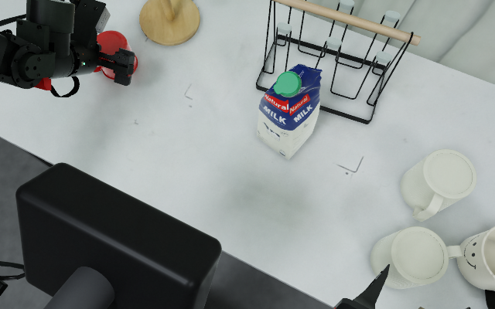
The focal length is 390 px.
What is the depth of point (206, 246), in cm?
27.3
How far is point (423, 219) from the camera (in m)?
0.611
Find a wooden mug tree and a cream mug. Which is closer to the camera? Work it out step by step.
Wooden mug tree: at (165, 20), depth ≈ 81.2 cm
Cream mug: at (418, 254), depth ≈ 54.7 cm
Compare the depths: 54.7 < 81.2
Answer: cream mug
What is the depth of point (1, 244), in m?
1.388
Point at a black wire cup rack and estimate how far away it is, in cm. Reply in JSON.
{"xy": [390, 32], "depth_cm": 58.5}
